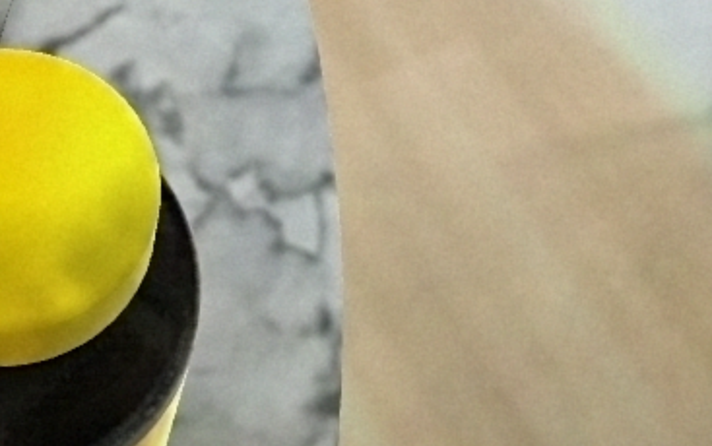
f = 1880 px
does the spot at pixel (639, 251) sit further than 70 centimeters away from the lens Yes
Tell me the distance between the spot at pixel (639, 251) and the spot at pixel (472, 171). 14 centimeters
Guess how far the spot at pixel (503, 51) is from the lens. 146 centimeters
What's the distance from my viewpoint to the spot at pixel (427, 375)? 132 centimeters
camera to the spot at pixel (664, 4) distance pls 151 centimeters
